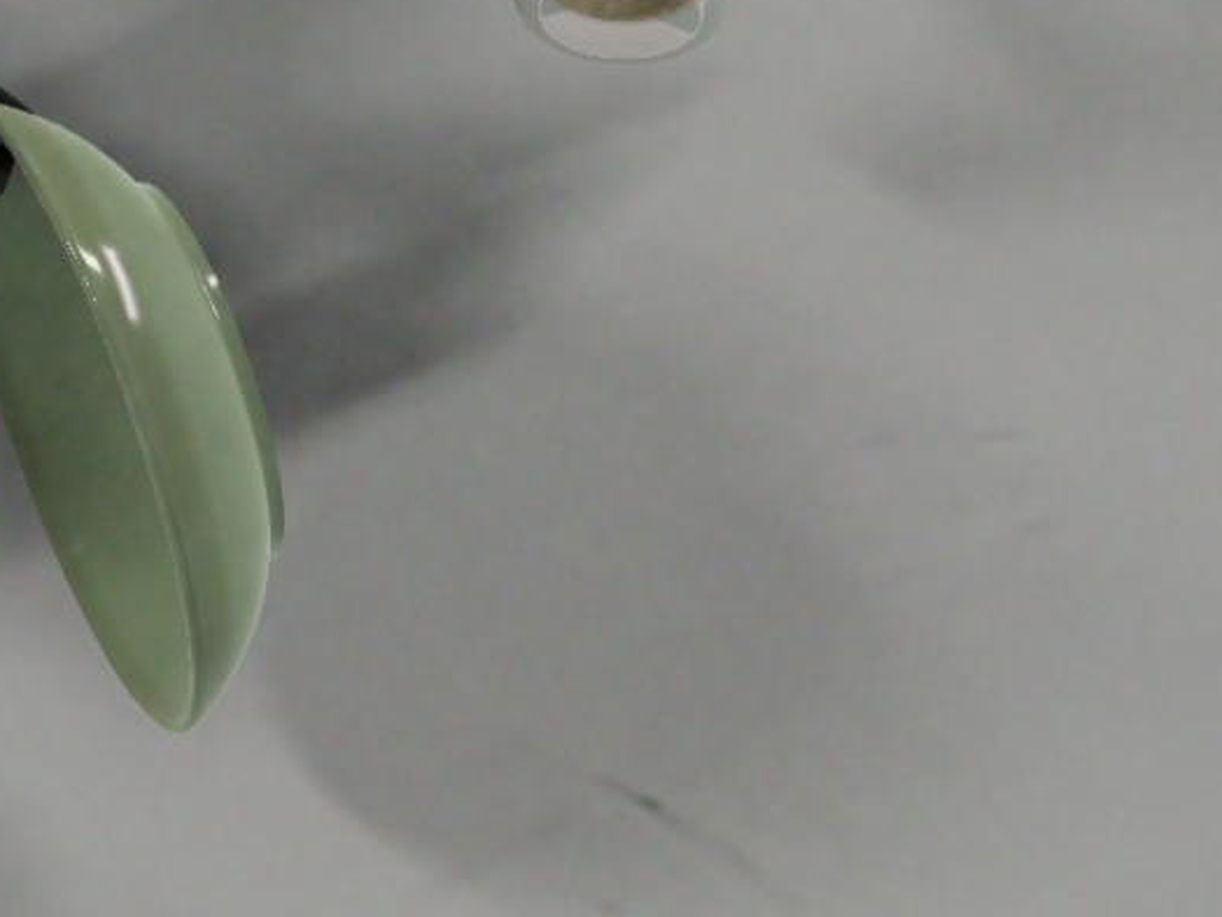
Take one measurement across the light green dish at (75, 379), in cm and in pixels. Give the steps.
Physical size ~ 8.8 cm
Edges: (34, 114), (225, 688)
Apparent size = sqrt((225 - 34)**2 + (688 - 114)**2) = 605 px
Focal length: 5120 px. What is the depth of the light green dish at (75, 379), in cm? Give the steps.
Depth = focal length * physical size / apparent size = 5120 * 8.8 / 605 = 74.5 cm
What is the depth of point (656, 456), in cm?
89.7
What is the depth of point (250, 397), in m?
0.75
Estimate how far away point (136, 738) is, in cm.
83.2
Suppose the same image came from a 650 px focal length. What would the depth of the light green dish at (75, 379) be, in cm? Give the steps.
Depth = focal length * physical size / apparent size = 650 * 8.8 / 605 = 9.5 cm
